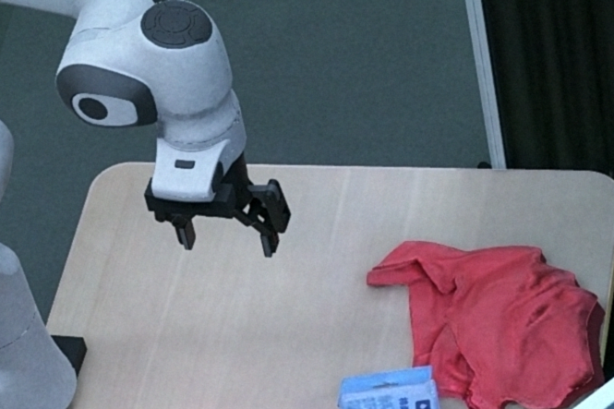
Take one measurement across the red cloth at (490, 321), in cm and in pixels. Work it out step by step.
True span ≈ 21.9 cm
Edges: (412, 364), (575, 276)
Span in pixels = √((575 - 412)² + (364 - 276)²) = 185 px
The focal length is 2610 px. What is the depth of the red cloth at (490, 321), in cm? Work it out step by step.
Distance from the camera = focal length × true span / span in pixels = 2610 × 21.9 / 185 = 309.0 cm
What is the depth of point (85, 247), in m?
3.329
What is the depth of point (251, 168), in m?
3.364
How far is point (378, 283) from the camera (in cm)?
318.1
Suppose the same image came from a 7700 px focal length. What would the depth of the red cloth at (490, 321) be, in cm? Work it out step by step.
Distance from the camera = focal length × true span / span in pixels = 7700 × 21.9 / 185 = 911.5 cm
